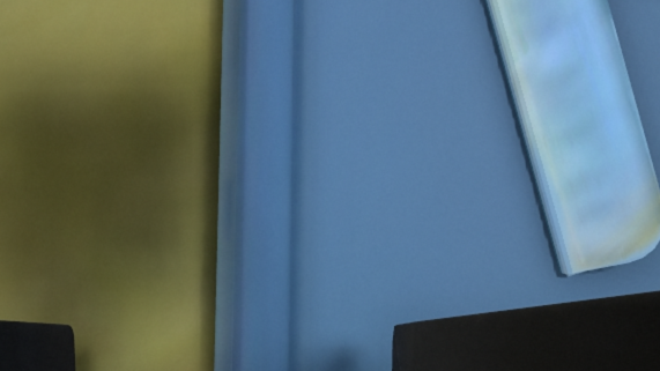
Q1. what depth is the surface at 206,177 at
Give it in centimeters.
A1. 12.0 cm

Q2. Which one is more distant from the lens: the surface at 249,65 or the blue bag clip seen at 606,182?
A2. The blue bag clip seen at 606,182

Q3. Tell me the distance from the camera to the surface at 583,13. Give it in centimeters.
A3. 11.4 cm

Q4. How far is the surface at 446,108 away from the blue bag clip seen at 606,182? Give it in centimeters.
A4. 3.1 cm

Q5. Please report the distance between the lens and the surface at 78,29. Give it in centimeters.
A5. 12.1 cm

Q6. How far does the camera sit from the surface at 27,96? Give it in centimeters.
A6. 12.0 cm

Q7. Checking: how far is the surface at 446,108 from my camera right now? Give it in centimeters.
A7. 12.1 cm

